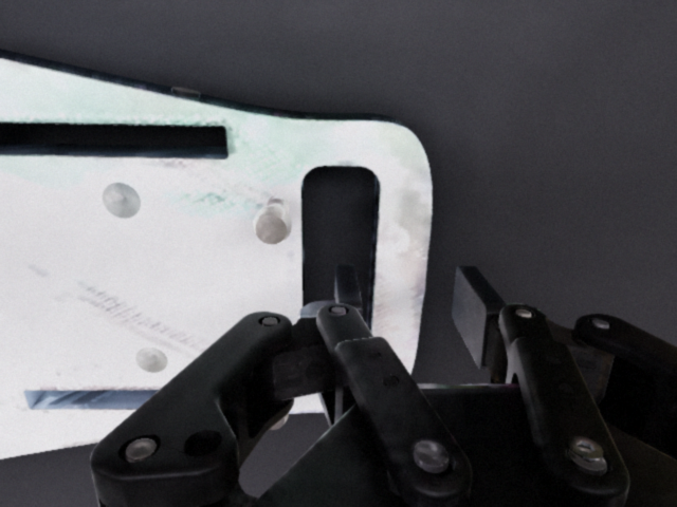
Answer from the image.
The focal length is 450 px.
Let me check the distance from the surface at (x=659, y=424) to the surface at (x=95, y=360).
19.4 cm
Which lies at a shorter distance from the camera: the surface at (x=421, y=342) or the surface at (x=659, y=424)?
The surface at (x=659, y=424)
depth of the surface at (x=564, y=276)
20.1 cm
